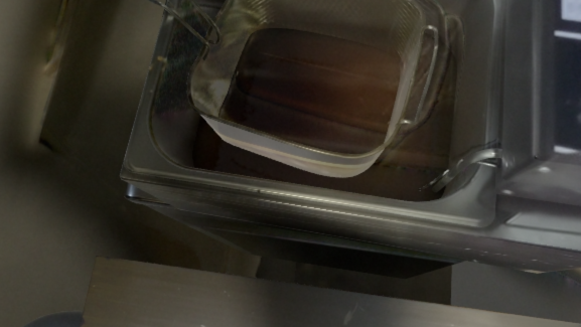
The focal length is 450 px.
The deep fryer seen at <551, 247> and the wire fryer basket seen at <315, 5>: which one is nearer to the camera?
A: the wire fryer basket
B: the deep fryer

B

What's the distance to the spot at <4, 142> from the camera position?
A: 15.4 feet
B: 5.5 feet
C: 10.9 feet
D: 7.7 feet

B

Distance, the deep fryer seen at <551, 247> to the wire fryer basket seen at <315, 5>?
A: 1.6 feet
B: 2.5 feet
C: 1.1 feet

C

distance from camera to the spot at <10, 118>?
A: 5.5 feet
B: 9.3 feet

A

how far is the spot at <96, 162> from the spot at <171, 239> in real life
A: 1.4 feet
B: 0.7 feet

A

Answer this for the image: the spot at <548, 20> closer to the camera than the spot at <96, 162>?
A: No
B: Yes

B

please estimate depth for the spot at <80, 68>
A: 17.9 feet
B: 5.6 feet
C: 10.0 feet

B

